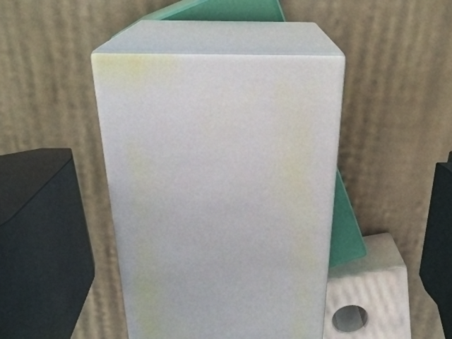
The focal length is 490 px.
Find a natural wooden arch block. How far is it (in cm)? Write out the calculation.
Location: (220, 151)
Endpoints: (107, 179), (335, 179)
Apparent size = 335 - 107 = 228 px
Actual size ≈ 3.0 cm
Distance from the camera = focal length · actual size / apparent size = 490 · 3.0 / 228 = 6.4 cm
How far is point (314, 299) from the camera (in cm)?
7.3
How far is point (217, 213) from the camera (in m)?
0.066
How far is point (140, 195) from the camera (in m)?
0.064
